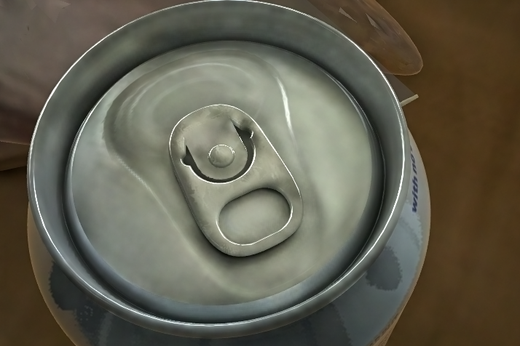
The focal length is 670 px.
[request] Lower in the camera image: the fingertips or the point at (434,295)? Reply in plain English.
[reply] In the camera image, the point at (434,295) appears lower than the fingertips.
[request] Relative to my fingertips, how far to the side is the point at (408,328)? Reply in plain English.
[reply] For the point at (408,328): 4.3 centimetres right.
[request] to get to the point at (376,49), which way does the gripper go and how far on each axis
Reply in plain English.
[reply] To get to the point at (376,49): 3.1 centimetres right, 1.0 centimetres up and 8.9 centimetres forward.
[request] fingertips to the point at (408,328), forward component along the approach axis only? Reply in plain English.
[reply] Around 6.7 centimetres to go.
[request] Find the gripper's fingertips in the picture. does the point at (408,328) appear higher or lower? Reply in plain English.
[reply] The point at (408,328) is lower in the picture.
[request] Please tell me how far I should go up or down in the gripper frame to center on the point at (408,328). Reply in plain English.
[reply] 7.2 centimetres down.
